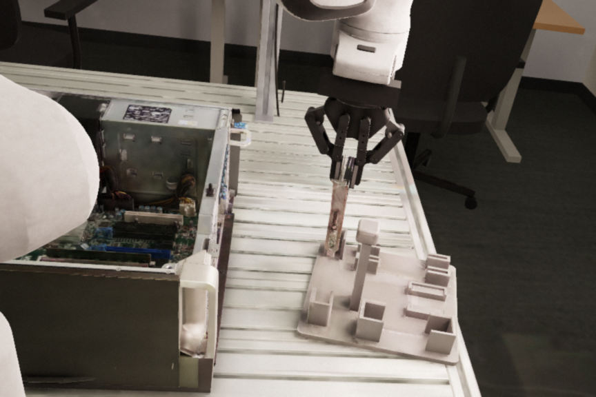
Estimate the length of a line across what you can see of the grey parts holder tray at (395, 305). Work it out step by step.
True span ≈ 22.0 cm
Edges: (311, 273), (456, 301)
Span in the image = √((456 − 311)² + (301 − 273)²) = 148 px
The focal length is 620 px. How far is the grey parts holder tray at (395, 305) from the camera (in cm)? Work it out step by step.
Distance = focal length × true span ÷ span in the image = 620 × 22.0 ÷ 148 = 92.2 cm
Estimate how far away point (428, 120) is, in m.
2.290
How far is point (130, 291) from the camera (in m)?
0.634
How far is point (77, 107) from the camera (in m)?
0.906
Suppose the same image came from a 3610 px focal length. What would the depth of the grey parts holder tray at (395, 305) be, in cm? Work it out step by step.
Distance = focal length × true span ÷ span in the image = 3610 × 22.0 ÷ 148 = 536.6 cm
